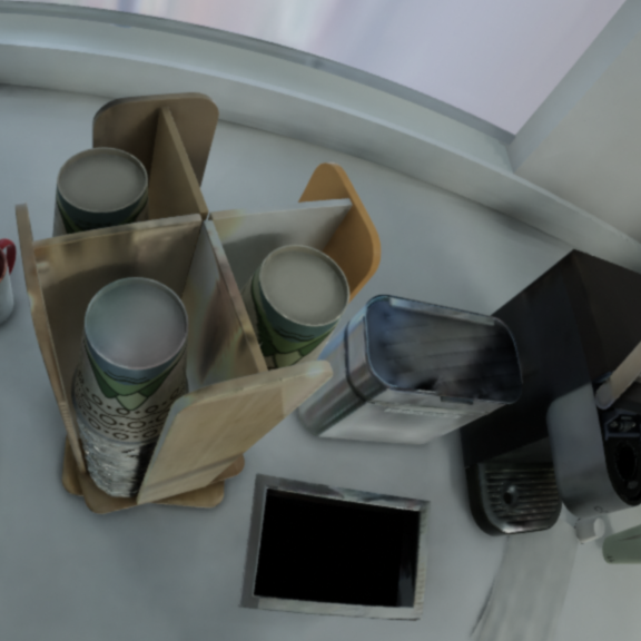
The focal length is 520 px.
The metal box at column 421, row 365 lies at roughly 61 centimeters from the camera.
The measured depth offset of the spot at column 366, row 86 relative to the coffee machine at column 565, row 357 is 40 centimeters.
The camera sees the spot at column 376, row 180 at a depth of 107 centimeters.
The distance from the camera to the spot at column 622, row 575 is 87 centimeters.
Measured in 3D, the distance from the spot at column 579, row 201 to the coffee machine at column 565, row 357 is 68 centimeters.
